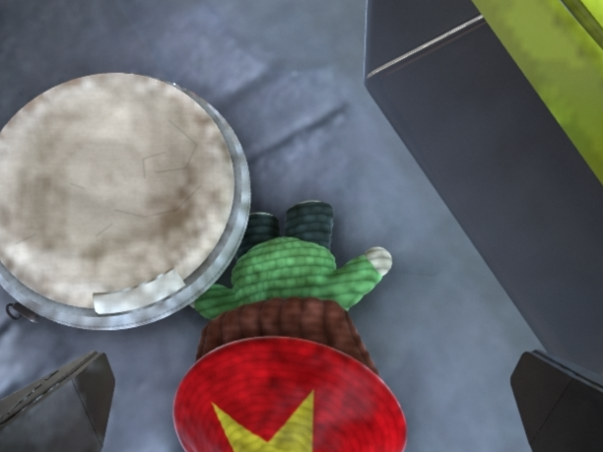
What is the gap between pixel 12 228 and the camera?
19.5cm

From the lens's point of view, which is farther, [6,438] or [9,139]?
[9,139]

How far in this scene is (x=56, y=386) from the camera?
0.308 ft

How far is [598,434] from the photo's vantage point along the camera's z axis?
9.5cm

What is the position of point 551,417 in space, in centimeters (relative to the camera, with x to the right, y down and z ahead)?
(4.6, 3.5, 10.9)

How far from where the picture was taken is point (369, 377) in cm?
17.1

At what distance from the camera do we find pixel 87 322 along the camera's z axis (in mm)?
201

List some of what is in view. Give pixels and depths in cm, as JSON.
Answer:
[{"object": "beige round container", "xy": [71, 169], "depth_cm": 20.3}, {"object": "crochet doll", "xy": [296, 388], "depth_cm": 16.9}, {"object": "green lid", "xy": [546, 35], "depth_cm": 12.2}]

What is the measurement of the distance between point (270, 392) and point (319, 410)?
0.050 feet

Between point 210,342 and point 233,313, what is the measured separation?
0.039 ft

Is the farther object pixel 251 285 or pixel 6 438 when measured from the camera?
pixel 251 285

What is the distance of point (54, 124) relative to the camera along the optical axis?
208 mm

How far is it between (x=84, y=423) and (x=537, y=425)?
0.282 feet

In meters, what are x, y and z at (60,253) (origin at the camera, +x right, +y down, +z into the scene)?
(-0.081, 0.009, 0.193)

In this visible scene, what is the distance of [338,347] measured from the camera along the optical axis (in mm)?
178

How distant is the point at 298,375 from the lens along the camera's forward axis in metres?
0.169

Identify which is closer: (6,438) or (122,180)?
(6,438)

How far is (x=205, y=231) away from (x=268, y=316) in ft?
0.131
